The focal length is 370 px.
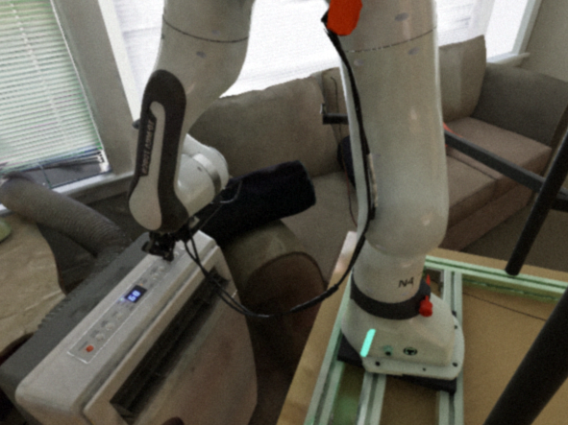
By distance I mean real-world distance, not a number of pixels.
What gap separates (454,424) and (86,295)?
77.2 cm

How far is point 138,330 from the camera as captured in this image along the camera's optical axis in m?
0.75

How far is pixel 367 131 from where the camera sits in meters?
0.43

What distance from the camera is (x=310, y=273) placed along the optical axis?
1.21 m

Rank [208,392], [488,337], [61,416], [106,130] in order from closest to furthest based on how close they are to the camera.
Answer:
1. [61,416]
2. [488,337]
3. [208,392]
4. [106,130]

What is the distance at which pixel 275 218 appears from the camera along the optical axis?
3.808 ft

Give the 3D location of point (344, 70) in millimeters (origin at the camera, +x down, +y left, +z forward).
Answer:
(-159, -68, 414)

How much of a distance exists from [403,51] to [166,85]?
27.6 cm

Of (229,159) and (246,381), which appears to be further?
(229,159)

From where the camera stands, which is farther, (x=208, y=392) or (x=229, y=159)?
(x=229, y=159)

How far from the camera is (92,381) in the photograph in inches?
26.12

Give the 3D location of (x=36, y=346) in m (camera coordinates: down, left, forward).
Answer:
(0.262, 0.482, 0.743)

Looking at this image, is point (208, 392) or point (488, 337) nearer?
point (488, 337)

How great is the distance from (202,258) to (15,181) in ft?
3.24

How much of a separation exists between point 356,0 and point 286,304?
1.04 m

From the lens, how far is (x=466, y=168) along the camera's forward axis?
187.4 centimetres

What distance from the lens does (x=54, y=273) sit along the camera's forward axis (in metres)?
1.22

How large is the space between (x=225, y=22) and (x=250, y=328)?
1.47 meters

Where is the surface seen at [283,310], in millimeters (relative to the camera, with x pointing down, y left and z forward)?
(329, 2, 1257)

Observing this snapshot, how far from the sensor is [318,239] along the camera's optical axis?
1.47 m

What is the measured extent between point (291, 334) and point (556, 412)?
81.0 centimetres

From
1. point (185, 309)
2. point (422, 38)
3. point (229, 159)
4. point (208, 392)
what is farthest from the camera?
point (229, 159)

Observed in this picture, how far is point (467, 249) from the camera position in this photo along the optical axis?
205.0 cm
